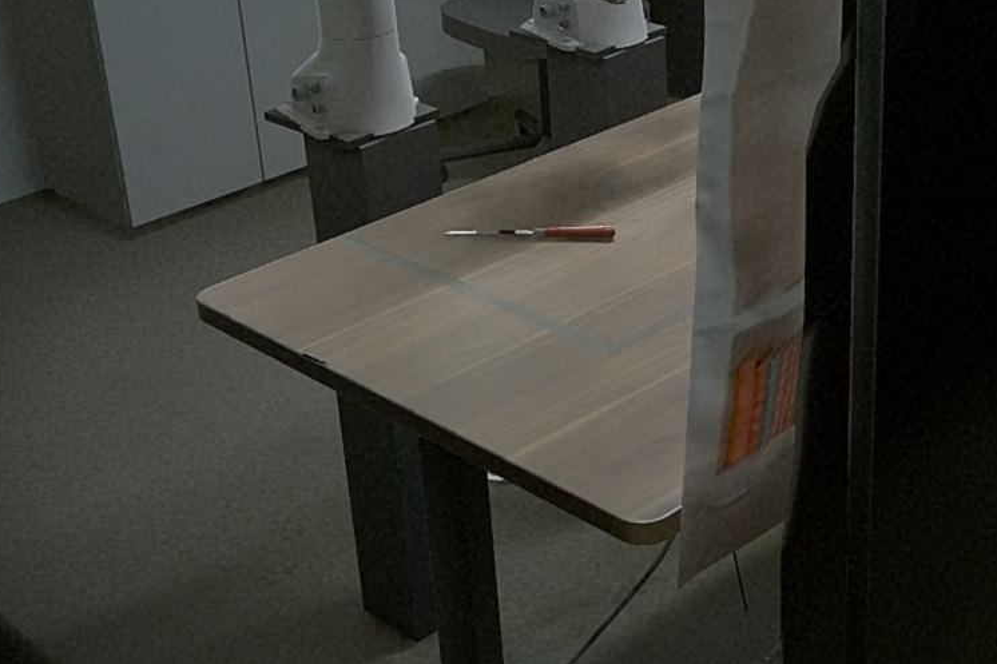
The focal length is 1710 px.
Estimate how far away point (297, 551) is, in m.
3.055
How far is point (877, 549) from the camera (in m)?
1.772
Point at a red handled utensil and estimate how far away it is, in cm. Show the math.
Pixel: (592, 233)
Opposite edges: (450, 231), (614, 231)
Apparent span = 614 - 450 = 164 px
Real span ≈ 21.0 cm
Depth = focal length × real span / apparent span = 1710 × 21.0 / 164 = 219.0 cm
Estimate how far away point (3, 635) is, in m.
2.869
